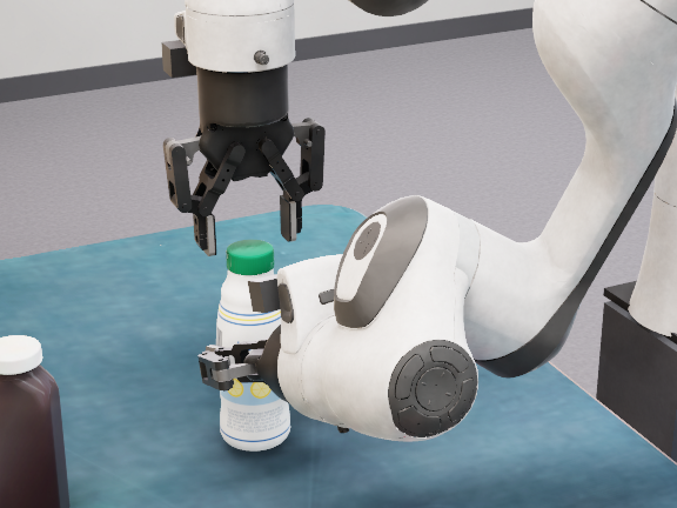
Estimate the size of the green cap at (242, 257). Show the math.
Real span: about 4.2 cm
Opposite edges: (225, 257), (273, 257)
Span in the image = 273 - 225 = 48 px
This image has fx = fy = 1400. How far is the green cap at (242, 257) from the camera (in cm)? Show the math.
Depth = focal length * real span / span in the image = 1400 * 4.2 / 48 = 122.5 cm
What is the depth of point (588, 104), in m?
0.956
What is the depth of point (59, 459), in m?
1.143
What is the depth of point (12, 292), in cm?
157.2
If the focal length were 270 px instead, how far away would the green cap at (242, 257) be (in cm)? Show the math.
Depth = focal length * real span / span in the image = 270 * 4.2 / 48 = 23.6 cm
